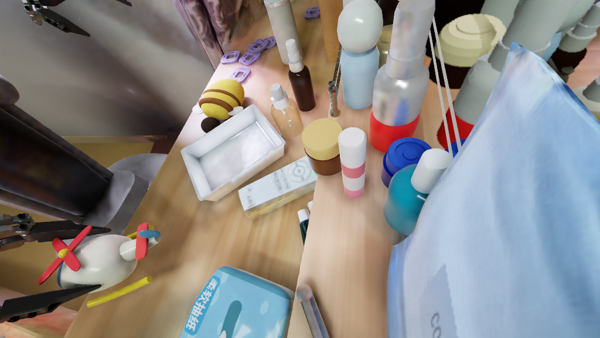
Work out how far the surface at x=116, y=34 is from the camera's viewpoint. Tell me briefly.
Roughly 83 centimeters.
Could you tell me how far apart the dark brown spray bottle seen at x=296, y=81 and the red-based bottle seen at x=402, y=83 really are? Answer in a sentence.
I get 22 centimeters.
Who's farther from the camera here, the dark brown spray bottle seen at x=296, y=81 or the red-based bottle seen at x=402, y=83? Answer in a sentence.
It's the dark brown spray bottle.
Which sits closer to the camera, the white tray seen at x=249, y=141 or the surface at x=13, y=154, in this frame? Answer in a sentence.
Pretty sure it's the white tray seen at x=249, y=141.
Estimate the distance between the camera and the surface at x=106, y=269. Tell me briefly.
About 22 centimeters from the camera.
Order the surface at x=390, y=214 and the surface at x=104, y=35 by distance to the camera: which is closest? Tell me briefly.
The surface at x=390, y=214, by the look of it.
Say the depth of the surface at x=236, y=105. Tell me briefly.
Depth: 40 centimeters.
